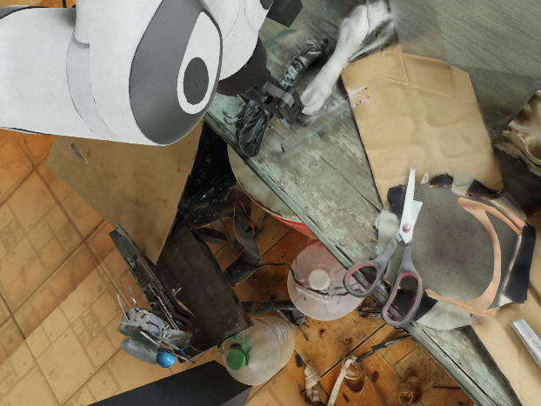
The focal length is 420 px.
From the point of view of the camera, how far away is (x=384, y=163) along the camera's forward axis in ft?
1.698

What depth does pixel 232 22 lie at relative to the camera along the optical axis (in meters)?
0.354

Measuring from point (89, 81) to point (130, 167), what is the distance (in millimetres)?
733

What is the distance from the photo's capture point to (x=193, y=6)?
28.1 centimetres

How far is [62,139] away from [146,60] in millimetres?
946

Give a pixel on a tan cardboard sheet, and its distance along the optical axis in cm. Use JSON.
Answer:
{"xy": [424, 133], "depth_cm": 51.1}

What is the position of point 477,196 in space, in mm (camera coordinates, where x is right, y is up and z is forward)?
(231, 8, 472)

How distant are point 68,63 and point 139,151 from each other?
693 mm

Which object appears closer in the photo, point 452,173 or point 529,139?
point 529,139

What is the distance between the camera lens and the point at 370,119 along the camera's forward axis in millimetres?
534

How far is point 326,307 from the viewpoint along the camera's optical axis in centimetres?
88.1

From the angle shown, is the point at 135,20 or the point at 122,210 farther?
the point at 122,210

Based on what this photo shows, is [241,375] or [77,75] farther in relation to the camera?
[241,375]

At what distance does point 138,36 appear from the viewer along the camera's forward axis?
10.36 inches

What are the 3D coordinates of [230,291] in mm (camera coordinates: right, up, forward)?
(-90, -202, 959)

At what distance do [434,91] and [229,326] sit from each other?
2.139 feet

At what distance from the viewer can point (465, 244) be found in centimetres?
46.7

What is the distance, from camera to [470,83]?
0.507m
